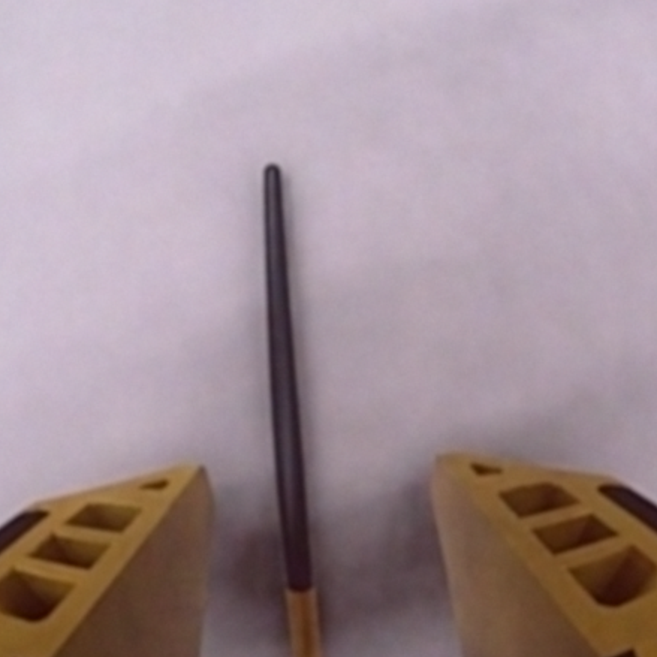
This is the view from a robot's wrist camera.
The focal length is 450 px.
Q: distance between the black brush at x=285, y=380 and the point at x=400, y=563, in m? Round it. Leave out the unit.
0.06
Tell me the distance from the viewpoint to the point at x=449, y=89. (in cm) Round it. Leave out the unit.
11
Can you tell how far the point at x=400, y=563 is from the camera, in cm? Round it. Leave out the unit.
11
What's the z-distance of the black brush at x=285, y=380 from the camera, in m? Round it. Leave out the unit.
0.10
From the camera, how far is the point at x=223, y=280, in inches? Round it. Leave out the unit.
4
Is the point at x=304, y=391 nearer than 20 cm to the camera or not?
Yes.
